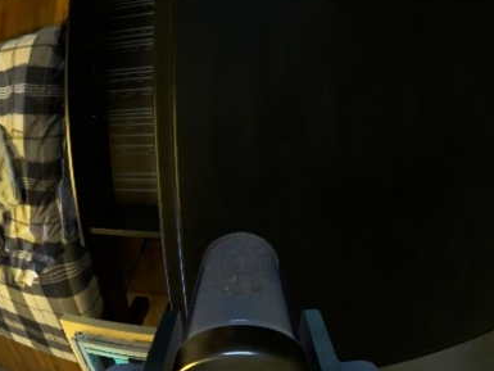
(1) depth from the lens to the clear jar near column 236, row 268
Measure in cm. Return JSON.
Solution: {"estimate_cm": 11.0}
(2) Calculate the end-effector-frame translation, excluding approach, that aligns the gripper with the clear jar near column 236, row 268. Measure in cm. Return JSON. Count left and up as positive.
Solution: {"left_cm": 0.2, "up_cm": 2.0}
